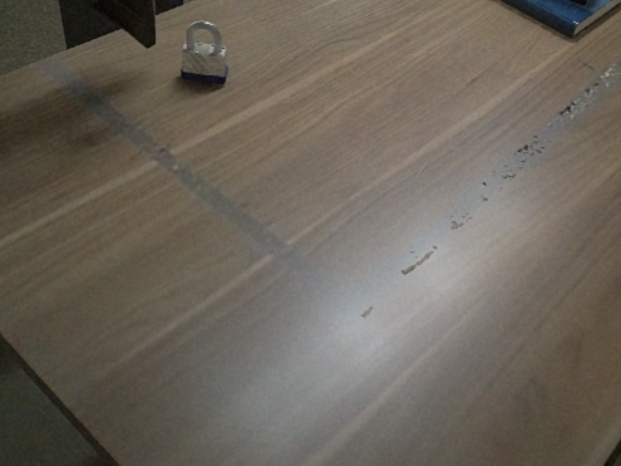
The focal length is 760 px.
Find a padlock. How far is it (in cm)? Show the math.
Location: (205, 57)
Endpoints: (182, 51), (225, 53)
Span in the image = √((225 − 182)² + (53 − 51)²) = 43 px
Actual span ≈ 4.8 cm
Distance from the camera = focal length × actual span / span in the image = 760 × 4.8 / 43 = 84.8 cm
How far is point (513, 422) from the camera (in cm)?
62.9
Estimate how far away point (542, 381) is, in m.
0.66
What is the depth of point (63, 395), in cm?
58.6
